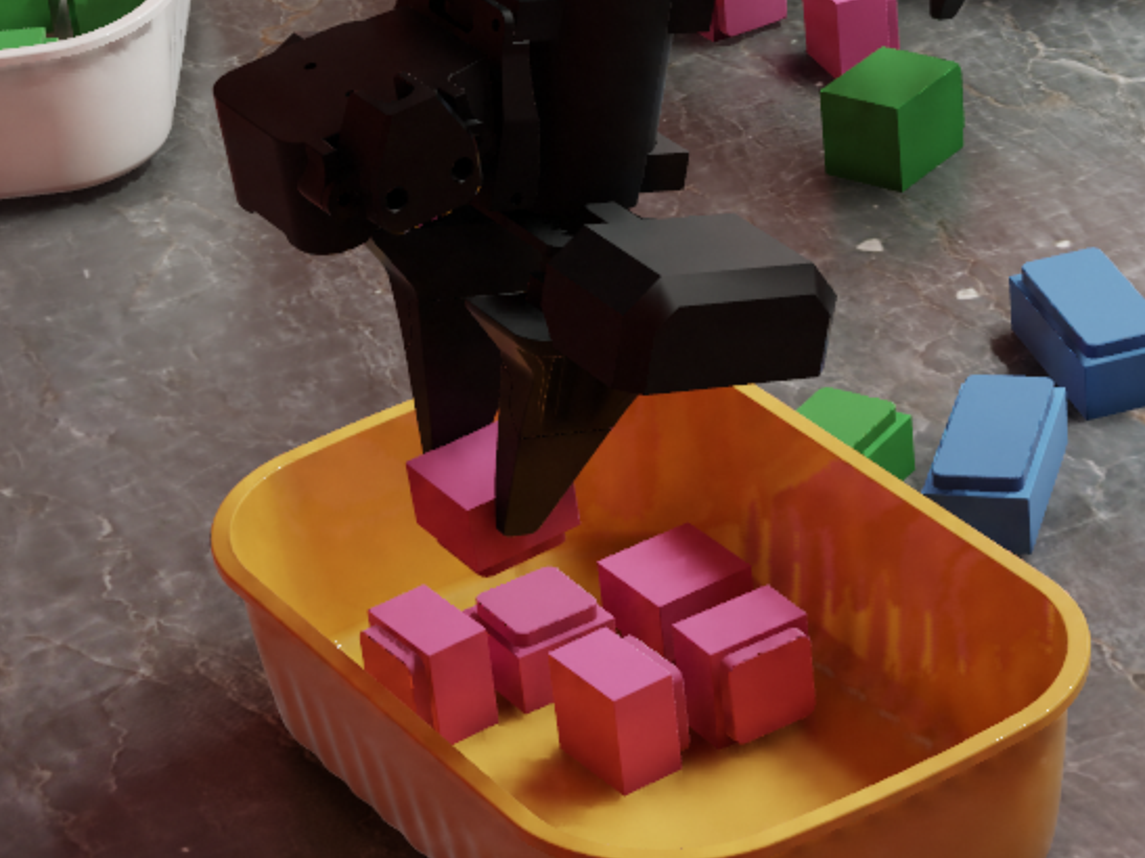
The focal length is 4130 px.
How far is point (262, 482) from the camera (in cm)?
115.1
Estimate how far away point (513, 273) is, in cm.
107.2
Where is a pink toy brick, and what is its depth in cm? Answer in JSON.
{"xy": [622, 718], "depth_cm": 110.2}
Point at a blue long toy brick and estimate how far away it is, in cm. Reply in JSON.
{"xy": [1083, 348], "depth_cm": 125.3}
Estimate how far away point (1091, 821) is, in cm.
108.7
